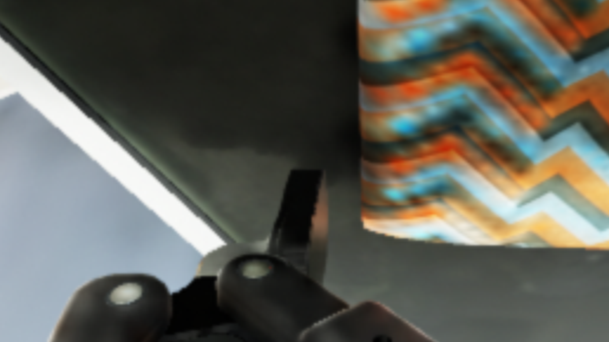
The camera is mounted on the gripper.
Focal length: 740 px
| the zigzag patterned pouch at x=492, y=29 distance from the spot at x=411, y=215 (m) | 0.060 |
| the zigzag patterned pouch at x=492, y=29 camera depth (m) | 0.117 |
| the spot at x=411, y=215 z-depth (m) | 0.166 |
